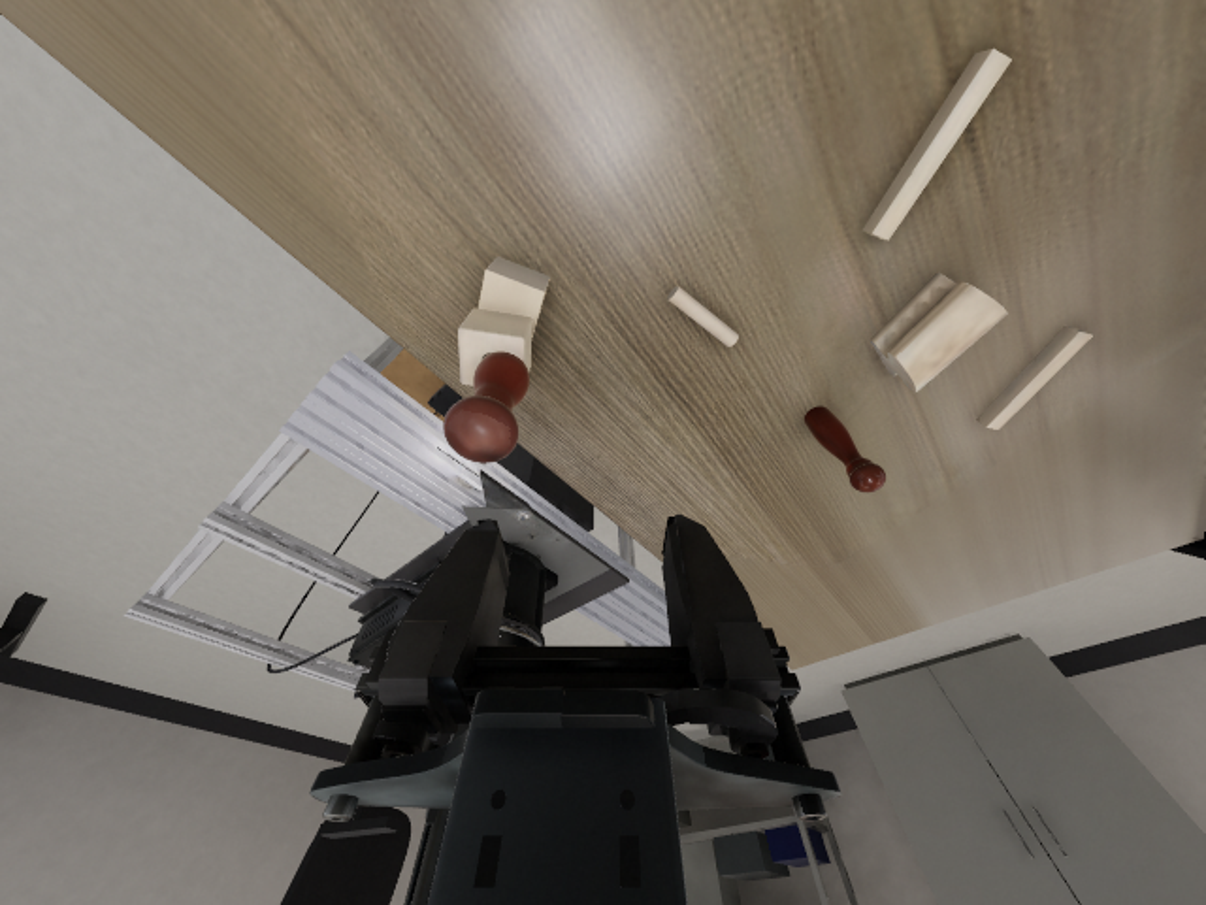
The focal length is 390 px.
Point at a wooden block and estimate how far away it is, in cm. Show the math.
Pixel: (931, 332)
Edge pixels: (910, 298), (959, 355)
Apparent span = √((959 - 910)² + (355 - 298)²) = 75 px
True span ≈ 4.1 cm
Distance = focal length × true span / apparent span = 390 × 4.1 / 75 = 21.3 cm
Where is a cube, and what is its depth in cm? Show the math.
Pixel: (515, 332)
Edge pixels: (458, 347), (530, 347)
Apparent span = 530 - 458 = 72 px
True span ≈ 3.3 cm
Distance = focal length × true span / apparent span = 390 × 3.3 / 72 = 17.9 cm
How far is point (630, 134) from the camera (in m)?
0.180
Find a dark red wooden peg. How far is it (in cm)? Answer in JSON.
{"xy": [481, 413], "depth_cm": 13.9}
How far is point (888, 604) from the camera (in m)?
0.424
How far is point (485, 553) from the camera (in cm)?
11.0
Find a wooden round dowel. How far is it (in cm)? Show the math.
Pixel: (679, 296)
Edge pixels: (670, 291), (735, 342)
Apparent span = √((735 - 670)² + (342 - 291)²) = 83 px
True span ≈ 5.0 cm
Distance = focal length × true span / apparent span = 390 × 5.0 / 83 = 23.5 cm
